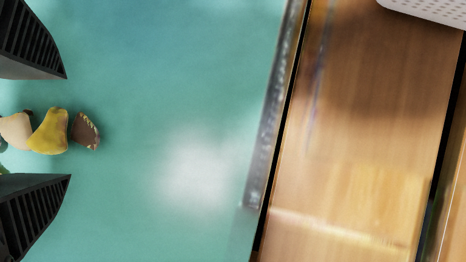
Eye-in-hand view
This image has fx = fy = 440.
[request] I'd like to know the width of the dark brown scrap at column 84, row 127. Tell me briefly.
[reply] Looks like 0.5 in.
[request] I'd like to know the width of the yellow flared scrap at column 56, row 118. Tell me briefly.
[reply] Looks like 0.5 in.
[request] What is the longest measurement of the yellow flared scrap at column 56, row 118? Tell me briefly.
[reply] I'd say 0.8 in.
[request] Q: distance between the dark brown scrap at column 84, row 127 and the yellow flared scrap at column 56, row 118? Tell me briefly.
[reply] My estimate is 0.5 in.
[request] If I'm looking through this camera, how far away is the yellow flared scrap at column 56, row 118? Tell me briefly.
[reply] 7.4 in from the camera.
